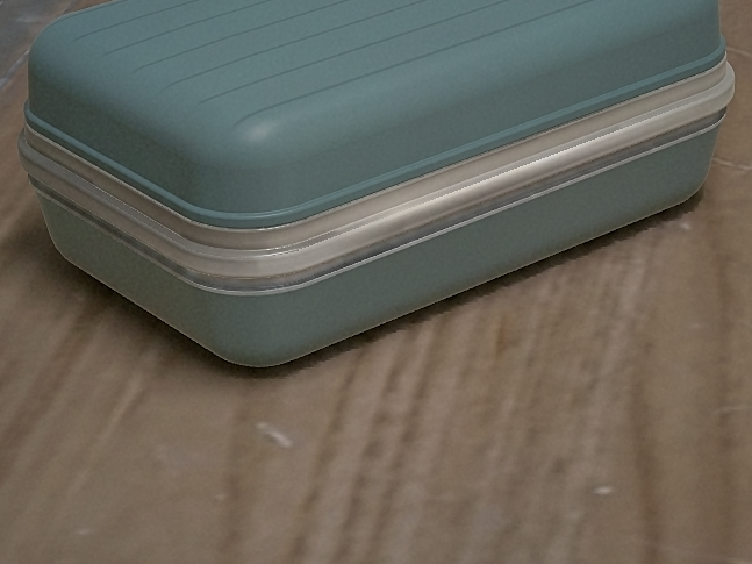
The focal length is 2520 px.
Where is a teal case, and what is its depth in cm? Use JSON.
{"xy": [194, 290], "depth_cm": 41.6}
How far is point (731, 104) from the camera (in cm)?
52.2
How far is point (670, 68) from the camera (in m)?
0.454
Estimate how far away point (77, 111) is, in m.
0.432
